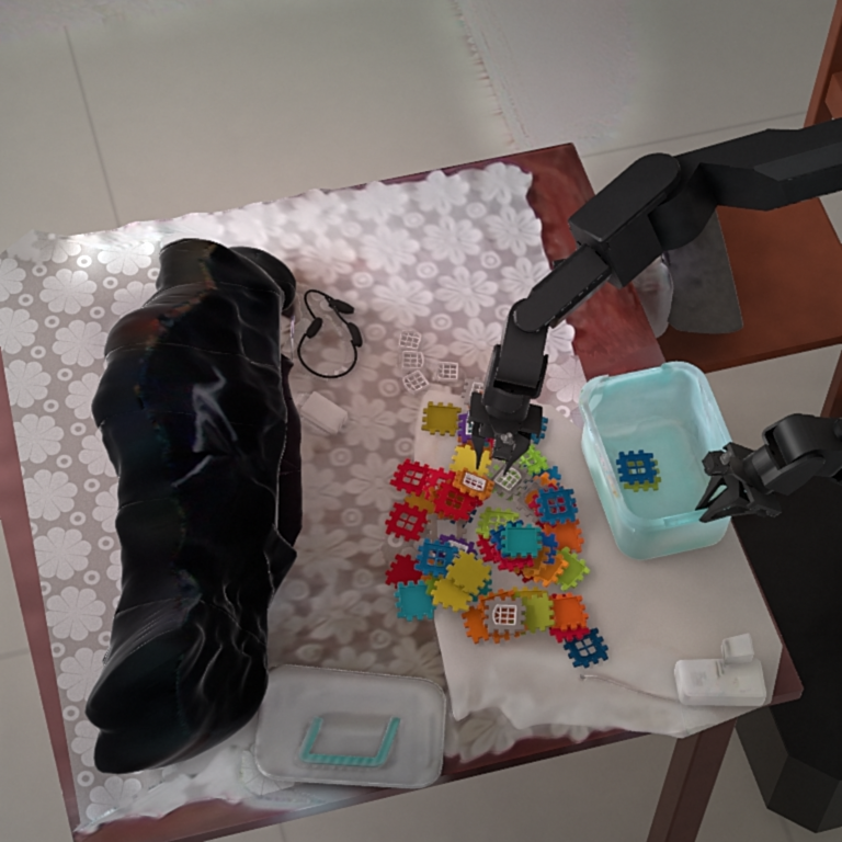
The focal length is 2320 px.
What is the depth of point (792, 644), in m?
3.73
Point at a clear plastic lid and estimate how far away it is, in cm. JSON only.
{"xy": [345, 709], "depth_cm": 310.1}
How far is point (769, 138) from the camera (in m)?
3.15
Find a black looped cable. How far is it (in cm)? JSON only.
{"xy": [338, 304], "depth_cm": 345.8}
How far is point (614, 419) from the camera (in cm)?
336.2
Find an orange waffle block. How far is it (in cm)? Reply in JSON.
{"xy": [464, 474], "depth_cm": 329.0}
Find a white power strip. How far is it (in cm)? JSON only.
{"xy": [708, 674], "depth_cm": 312.9}
